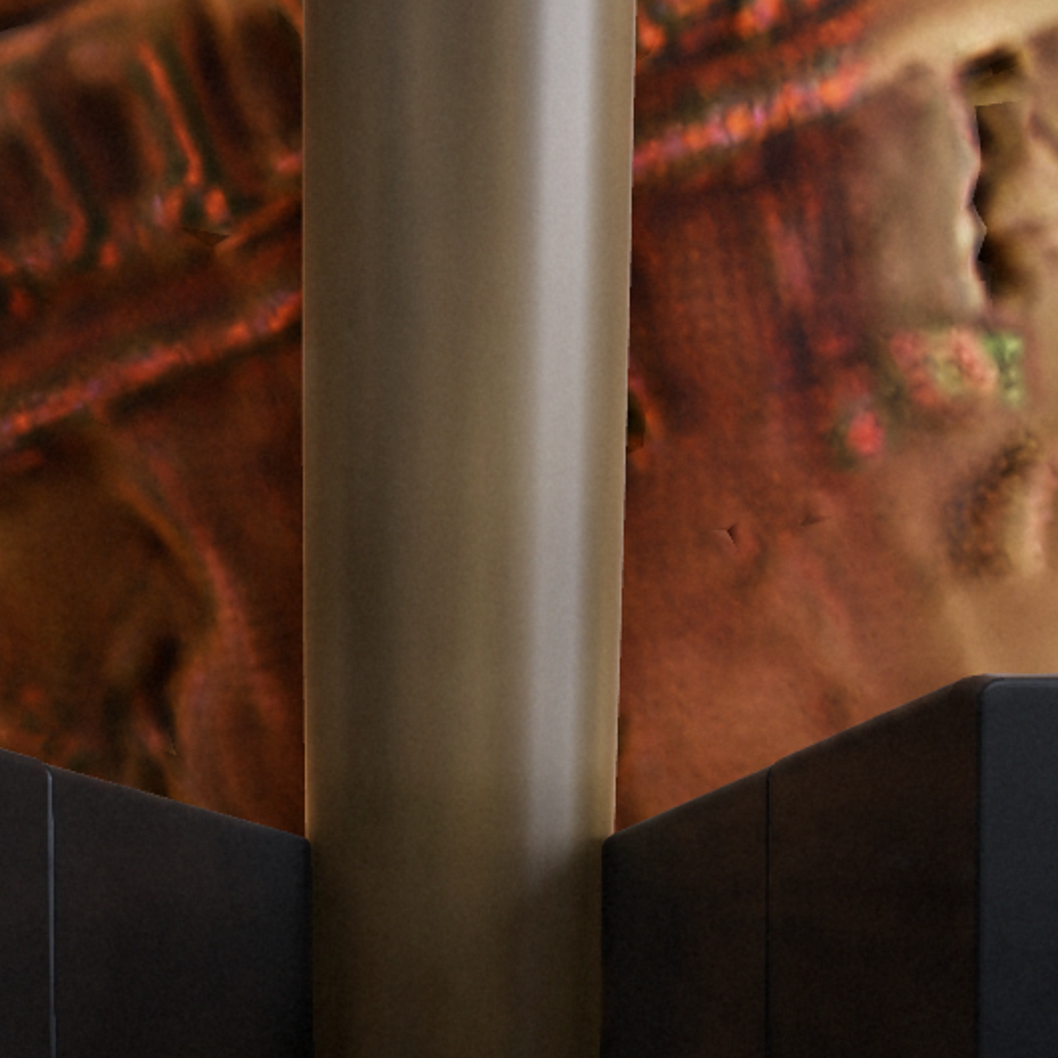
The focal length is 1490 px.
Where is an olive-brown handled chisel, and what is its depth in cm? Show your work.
Pixel: (461, 534)
Opposite edges: (302, 473), (625, 473)
Size in the image = 625 − 302 = 323 px
Actual size ≈ 2.1 cm
Distance = focal length × actual size ÷ size in the image = 1490 × 2.1 ÷ 323 = 9.7 cm
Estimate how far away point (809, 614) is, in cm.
11.2
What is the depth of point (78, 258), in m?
0.114
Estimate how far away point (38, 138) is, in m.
0.114
